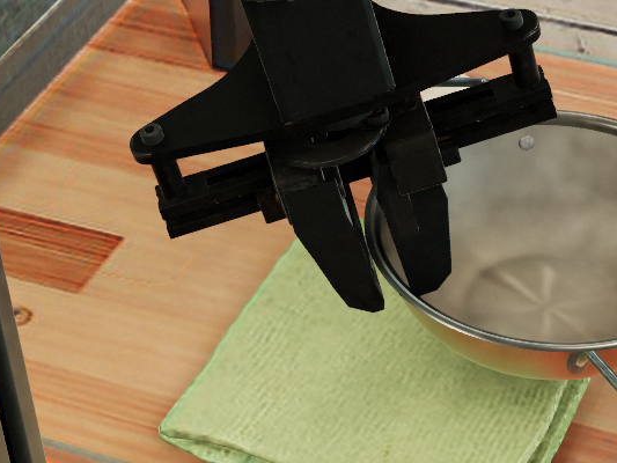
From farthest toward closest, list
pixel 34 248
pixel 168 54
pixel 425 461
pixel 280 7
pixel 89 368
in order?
pixel 168 54 → pixel 34 248 → pixel 89 368 → pixel 425 461 → pixel 280 7

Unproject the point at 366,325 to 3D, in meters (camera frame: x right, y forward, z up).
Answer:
(0.017, 0.619, -0.027)

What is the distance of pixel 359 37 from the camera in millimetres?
499

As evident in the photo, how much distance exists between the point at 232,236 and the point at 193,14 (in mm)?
129

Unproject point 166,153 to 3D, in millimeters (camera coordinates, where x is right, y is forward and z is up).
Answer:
(-34, 516, 19)

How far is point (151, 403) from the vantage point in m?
0.610

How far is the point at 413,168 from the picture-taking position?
521 mm

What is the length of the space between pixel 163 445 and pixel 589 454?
117 mm

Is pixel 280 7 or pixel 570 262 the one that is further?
pixel 570 262

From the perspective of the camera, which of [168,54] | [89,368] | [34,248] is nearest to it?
[89,368]

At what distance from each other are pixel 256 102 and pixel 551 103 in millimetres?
73

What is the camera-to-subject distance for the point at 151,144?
1.701ft

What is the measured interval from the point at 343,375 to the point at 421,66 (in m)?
0.120

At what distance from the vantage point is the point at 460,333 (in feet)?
1.756

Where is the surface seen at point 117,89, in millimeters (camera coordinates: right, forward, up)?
(-65, 734, 48)

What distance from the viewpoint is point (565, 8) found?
2.361ft

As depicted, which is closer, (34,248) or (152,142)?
(152,142)

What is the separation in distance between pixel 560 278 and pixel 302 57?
0.123 meters

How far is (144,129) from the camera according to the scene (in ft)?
1.705

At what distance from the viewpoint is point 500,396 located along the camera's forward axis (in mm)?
586

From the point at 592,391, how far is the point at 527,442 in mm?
40

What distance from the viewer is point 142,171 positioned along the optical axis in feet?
2.283

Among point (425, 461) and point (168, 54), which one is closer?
point (425, 461)
